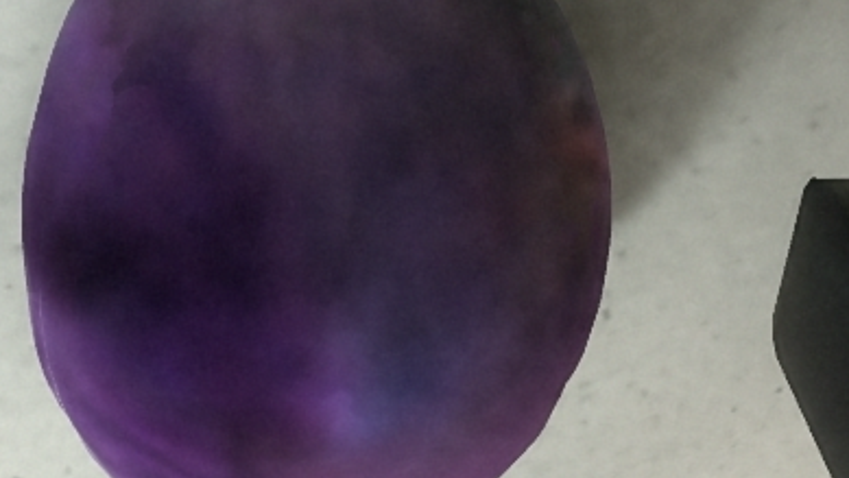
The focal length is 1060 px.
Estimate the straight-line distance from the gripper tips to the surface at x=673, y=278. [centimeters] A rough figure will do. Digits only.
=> 8
